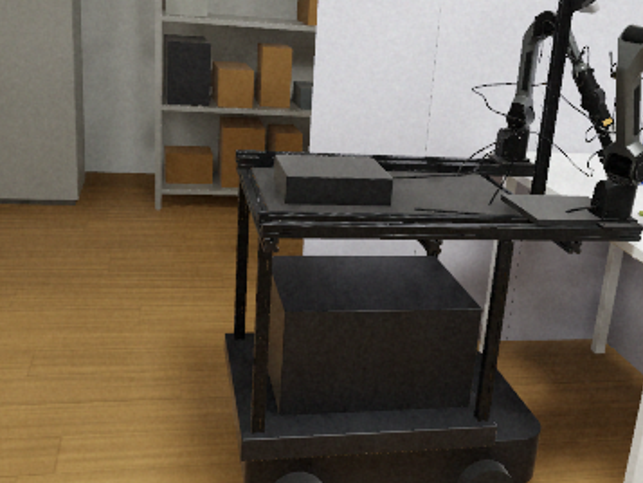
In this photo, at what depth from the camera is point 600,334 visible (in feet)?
10.187

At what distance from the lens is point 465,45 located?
278.4cm

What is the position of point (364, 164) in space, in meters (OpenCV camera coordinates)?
(0.111, -0.195, 2.149)

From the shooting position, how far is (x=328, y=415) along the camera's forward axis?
2.100m

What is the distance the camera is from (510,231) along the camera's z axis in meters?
1.860

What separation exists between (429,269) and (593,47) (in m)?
1.108

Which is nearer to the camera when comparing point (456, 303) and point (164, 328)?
point (456, 303)

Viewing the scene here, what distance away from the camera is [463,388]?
2.154 m

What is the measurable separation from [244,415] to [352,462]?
11.43 inches

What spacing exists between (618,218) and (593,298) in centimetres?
133.5

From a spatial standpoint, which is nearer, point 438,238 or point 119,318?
point 438,238

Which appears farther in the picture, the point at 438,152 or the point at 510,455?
the point at 438,152

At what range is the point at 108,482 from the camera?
87.19 inches

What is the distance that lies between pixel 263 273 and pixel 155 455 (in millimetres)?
765

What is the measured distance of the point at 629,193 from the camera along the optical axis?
1898 millimetres

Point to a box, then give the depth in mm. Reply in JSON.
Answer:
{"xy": [303, 179], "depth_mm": 1989}

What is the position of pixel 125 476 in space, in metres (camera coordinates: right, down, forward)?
(-0.512, 0.616, 2.240)

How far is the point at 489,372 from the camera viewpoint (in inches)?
81.46
